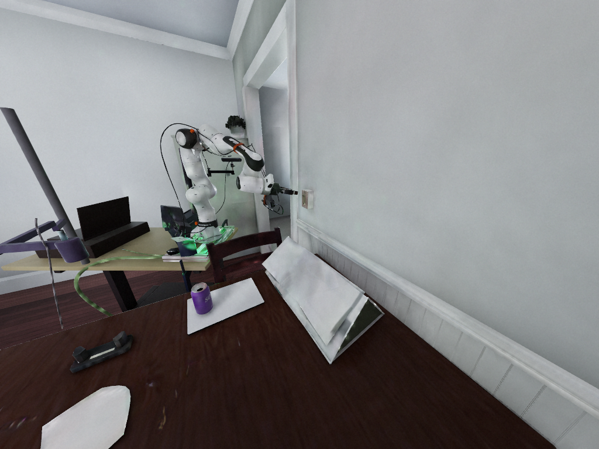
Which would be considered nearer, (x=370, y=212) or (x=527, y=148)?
(x=527, y=148)

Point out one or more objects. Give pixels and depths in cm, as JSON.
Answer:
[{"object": "white folded bag", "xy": [302, 275], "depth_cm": 79.9}, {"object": "black holder", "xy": [126, 341], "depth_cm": 61.1}, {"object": "potted plant", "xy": [238, 127], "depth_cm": 211.3}, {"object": "purple soda can", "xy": [196, 294], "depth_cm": 67.9}, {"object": "white rectangular sheet", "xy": [230, 303], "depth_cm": 78.1}, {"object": "white paper", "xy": [100, 431], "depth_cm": 41.9}]

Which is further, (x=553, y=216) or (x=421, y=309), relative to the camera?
(x=421, y=309)

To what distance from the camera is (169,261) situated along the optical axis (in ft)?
3.527

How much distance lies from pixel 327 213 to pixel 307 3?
1040 mm

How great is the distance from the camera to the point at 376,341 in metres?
0.627

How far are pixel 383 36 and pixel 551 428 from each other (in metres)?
1.152

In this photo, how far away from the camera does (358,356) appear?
57.9 centimetres

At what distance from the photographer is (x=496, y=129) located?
398 mm

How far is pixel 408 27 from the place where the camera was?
1.678 ft

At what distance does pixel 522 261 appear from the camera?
400 mm

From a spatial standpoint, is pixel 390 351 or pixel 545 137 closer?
pixel 545 137

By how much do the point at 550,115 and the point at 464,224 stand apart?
10.10 inches

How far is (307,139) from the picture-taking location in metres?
1.062

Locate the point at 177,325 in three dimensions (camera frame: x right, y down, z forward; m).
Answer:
(-0.481, 0.398, 0.688)

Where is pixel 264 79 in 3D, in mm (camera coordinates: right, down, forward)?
(-344, -1433, 1723)

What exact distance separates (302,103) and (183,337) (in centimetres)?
128.4

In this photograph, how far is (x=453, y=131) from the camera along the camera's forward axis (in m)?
0.464
